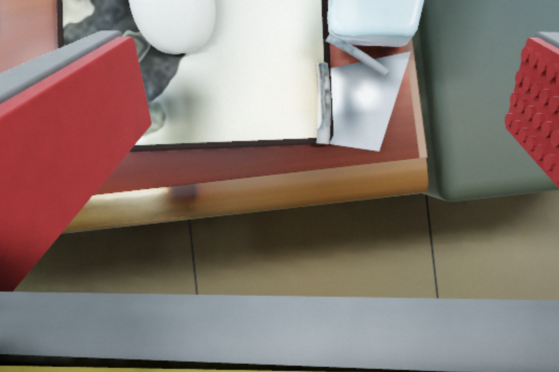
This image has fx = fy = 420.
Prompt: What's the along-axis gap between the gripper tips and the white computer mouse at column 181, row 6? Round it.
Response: 0.19 m

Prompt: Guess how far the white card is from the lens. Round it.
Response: 0.32 m

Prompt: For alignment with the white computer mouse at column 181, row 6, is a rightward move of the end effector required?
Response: No

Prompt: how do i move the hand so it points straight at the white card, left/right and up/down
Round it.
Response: 0.03 m to the right, 0.08 m down

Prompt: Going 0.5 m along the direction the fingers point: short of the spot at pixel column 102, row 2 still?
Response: No

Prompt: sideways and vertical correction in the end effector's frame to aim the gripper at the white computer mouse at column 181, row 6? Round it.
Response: 0.10 m to the left, 0.02 m down

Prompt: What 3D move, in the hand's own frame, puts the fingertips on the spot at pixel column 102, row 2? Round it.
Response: 0.17 m to the left, 0.02 m down, 0.23 m forward

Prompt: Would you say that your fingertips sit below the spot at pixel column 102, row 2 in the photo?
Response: Yes

